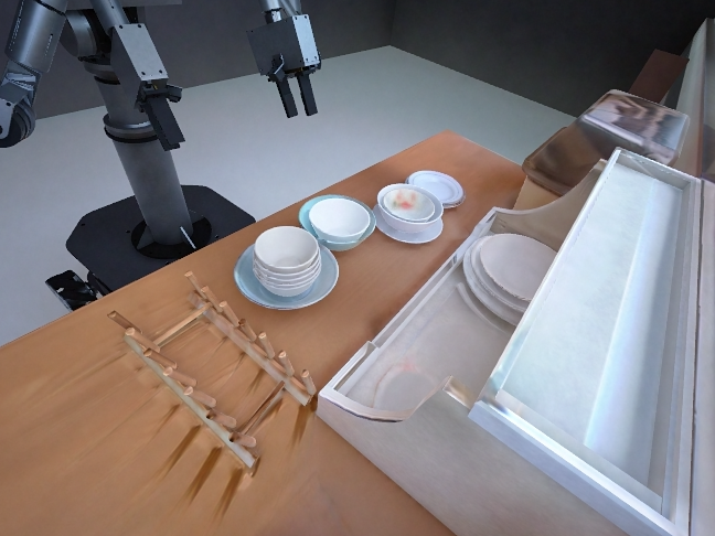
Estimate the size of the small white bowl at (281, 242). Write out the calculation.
Physical span ≈ 9.6 cm
Edges: (253, 249), (317, 249)
Span in pixels = 317 − 253 = 64 px
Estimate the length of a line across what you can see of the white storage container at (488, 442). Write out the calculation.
Physical span ≈ 35.0 cm
Edges: (358, 351), (693, 363)
Span in pixels = √((693 − 358)² + (363 − 351)²) = 335 px
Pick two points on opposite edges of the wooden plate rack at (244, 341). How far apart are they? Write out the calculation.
Physical span ≈ 12.9 cm
Edges: (176, 393), (247, 322)
Span in pixels = √((247 − 176)² + (393 − 322)²) = 100 px
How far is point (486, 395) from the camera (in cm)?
24.1
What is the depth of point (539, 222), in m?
0.73
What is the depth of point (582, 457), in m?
0.23
